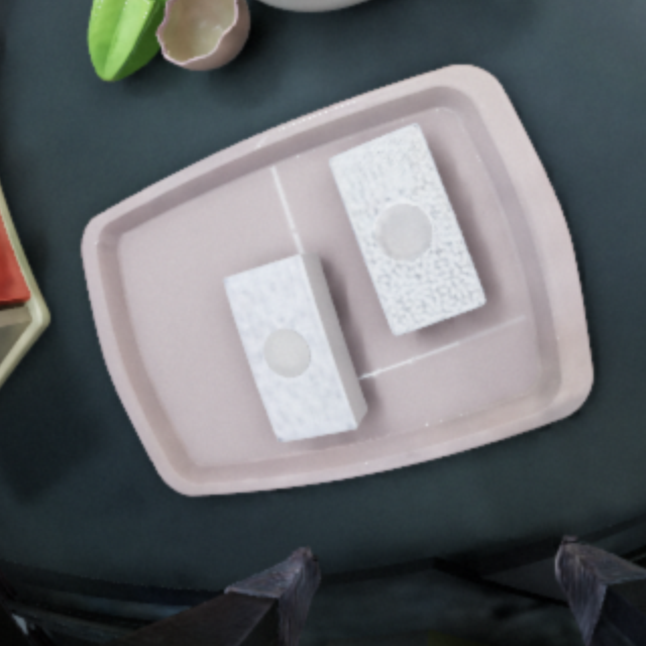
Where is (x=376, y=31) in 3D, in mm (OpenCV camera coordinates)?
(19, -124, 170)

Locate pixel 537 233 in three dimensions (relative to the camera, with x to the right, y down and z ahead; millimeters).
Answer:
(79, -32, 156)

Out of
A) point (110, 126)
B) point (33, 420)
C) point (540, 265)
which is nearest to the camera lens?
point (540, 265)

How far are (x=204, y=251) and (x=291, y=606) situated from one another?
0.515 feet

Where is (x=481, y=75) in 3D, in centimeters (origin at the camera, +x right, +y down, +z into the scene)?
(5.8, -9.3, 15.0)

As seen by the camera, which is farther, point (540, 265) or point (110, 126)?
point (110, 126)

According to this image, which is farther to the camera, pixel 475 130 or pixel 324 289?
pixel 324 289

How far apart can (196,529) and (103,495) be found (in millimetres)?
72

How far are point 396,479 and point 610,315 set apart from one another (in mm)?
120

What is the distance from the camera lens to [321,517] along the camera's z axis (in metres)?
0.224

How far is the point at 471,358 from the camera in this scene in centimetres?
18.3

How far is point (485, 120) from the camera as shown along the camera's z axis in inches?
6.04

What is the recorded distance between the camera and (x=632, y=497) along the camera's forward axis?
0.579ft

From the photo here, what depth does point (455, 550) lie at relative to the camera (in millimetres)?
207

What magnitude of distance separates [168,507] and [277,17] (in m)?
0.268

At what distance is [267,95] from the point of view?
190mm

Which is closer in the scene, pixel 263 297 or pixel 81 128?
pixel 263 297

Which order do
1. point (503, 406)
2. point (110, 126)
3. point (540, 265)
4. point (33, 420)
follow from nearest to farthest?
point (540, 265), point (503, 406), point (110, 126), point (33, 420)

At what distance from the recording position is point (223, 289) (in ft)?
0.692

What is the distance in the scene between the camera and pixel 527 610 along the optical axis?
0.565 ft

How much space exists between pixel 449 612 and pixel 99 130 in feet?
0.972

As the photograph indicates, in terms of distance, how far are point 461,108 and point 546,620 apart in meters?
0.233

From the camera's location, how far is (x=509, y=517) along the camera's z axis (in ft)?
0.642
